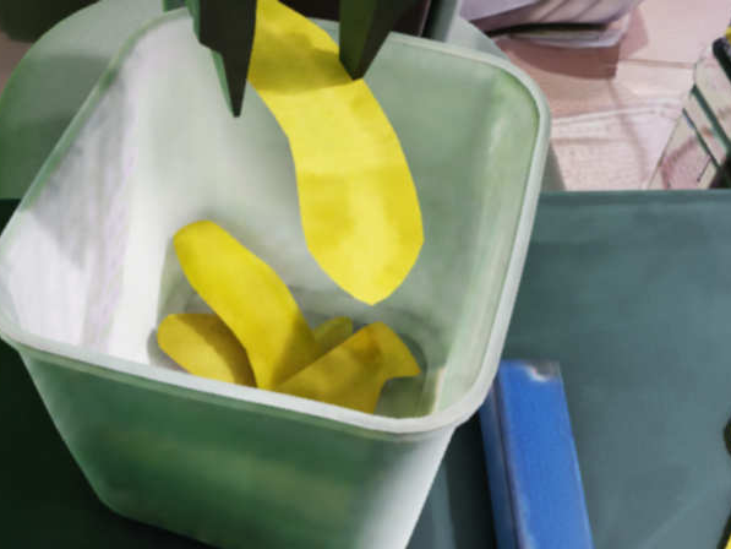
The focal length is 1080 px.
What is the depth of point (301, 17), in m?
0.284
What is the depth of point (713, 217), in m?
0.469
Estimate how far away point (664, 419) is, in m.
0.411
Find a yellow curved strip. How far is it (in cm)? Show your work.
Location: (333, 135)
Edge pixels: (294, 160), (390, 125)
Span in the image = √((390 − 294)² + (160 − 125)²) = 102 px
True span ≈ 2.5 cm
Distance = focal length × true span / span in the image = 1080 × 2.5 / 102 = 26.5 cm
